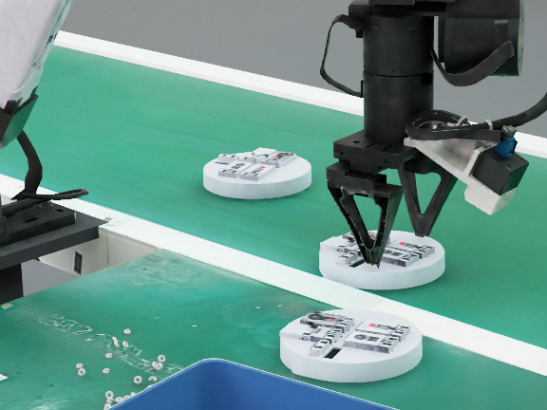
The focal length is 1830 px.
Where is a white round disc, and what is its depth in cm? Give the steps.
Pixel: (392, 348)
Edges: (280, 345), (421, 345)
Apparent size = 421 − 280 = 141 px
Physical size ≈ 10.4 cm
Depth = focal length × physical size ÷ apparent size = 1830 × 10.4 ÷ 141 = 135.0 cm
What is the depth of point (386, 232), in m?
1.481
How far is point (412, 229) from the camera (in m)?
1.646
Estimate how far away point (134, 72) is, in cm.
222.3
